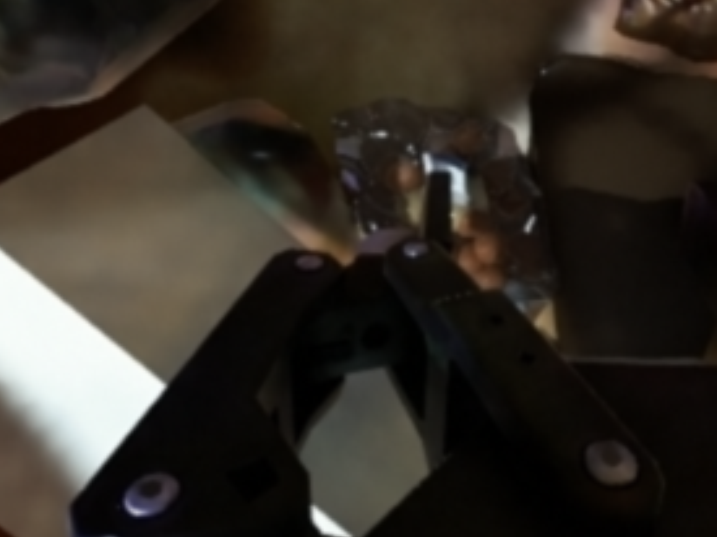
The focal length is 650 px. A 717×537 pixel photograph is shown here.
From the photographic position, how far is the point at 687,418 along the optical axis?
86 millimetres

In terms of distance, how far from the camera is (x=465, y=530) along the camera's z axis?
0.249 ft

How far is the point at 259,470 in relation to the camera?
8.4 centimetres

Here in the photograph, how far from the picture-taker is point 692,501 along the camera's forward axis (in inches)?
2.95

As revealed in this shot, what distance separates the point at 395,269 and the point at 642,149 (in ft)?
0.280

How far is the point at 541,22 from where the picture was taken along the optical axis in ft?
0.536

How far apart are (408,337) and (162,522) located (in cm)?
5.7

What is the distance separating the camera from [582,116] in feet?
0.521

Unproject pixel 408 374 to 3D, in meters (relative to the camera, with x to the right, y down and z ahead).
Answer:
(0.011, 0.018, 0.127)

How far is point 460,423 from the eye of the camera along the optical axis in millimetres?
106

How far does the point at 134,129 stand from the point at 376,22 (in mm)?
70

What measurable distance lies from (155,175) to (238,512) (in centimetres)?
10.2

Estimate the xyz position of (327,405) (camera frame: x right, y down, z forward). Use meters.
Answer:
(-0.004, 0.023, 0.124)

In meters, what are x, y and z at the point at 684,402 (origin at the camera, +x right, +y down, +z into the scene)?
(0.045, 0.018, 0.089)

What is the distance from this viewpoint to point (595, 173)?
0.166 metres

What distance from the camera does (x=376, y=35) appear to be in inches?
7.09
